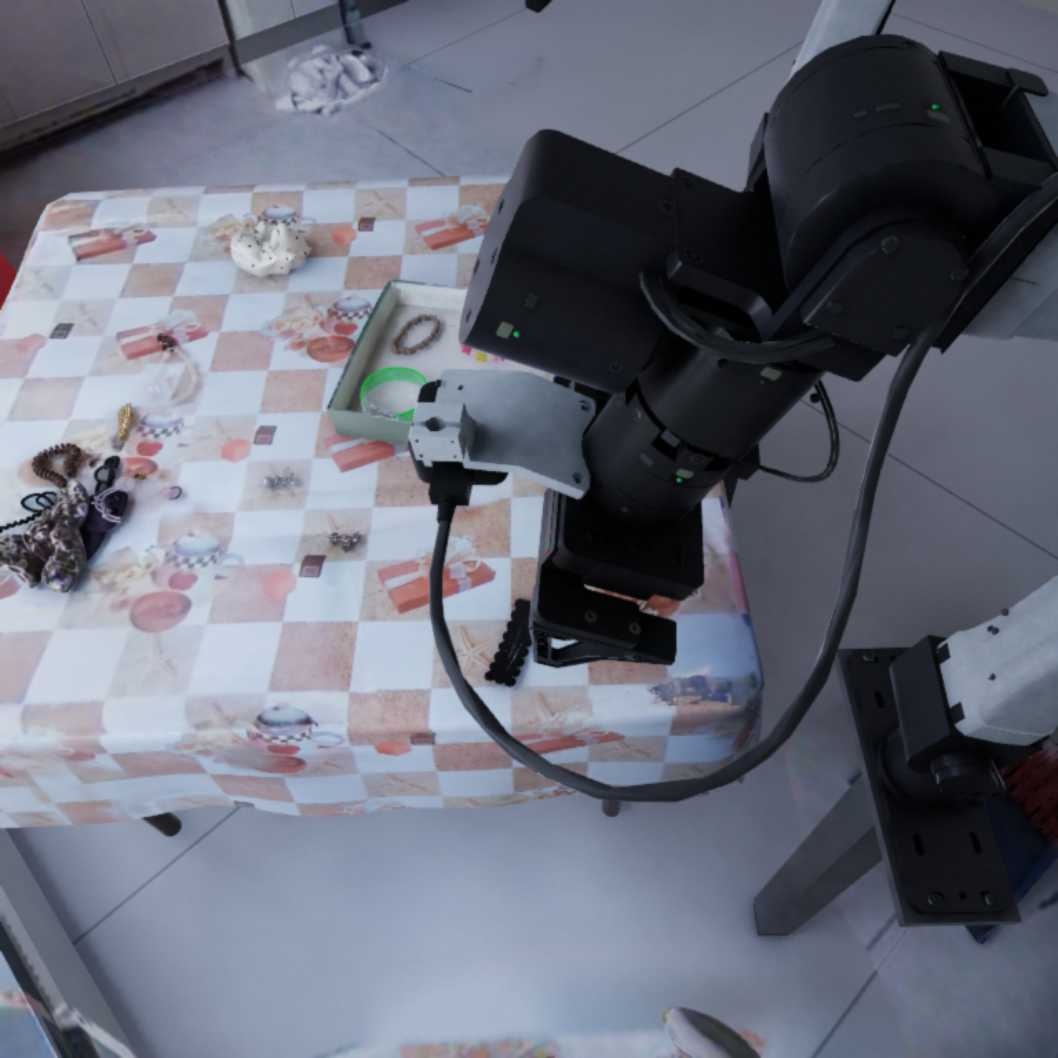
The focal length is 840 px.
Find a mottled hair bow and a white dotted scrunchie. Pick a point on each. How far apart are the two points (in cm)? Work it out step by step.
Mottled hair bow: pixel (48, 553), depth ≈ 77.0 cm
White dotted scrunchie: pixel (265, 248), depth ≈ 101.2 cm
Offset in the image plane ≈ 37.8 cm
Depth offset = 101.2 − 77.0 = 24.2 cm
Distance = √(offset in the image plane² + depth offset²) = √(37.8² + 24.2²) = 44.9 cm
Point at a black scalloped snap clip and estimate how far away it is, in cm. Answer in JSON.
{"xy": [495, 674], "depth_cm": 70.7}
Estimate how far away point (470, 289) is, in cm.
30.4
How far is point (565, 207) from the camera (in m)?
0.246
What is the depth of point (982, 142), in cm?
25.8
